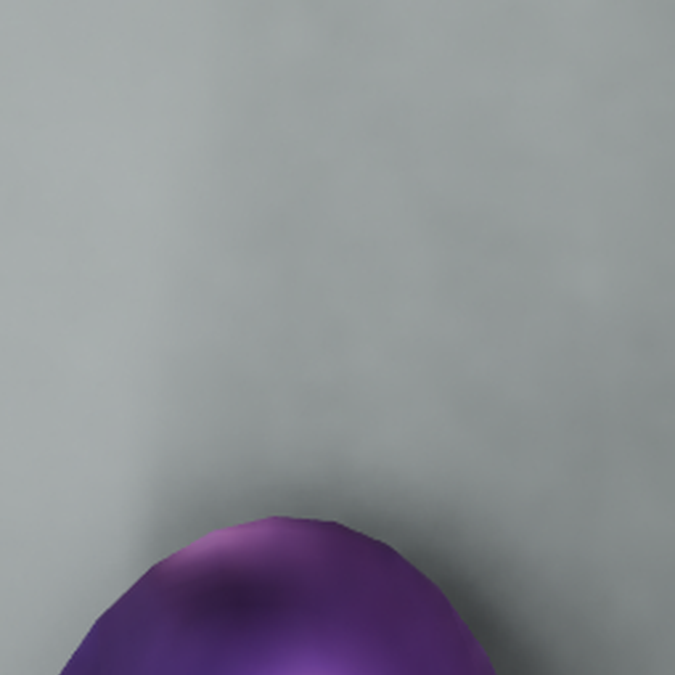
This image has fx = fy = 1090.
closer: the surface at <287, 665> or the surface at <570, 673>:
the surface at <287, 665>
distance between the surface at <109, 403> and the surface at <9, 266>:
22mm
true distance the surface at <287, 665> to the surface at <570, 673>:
55mm
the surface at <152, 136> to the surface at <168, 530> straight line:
50mm
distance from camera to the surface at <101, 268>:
139mm
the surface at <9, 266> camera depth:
140mm
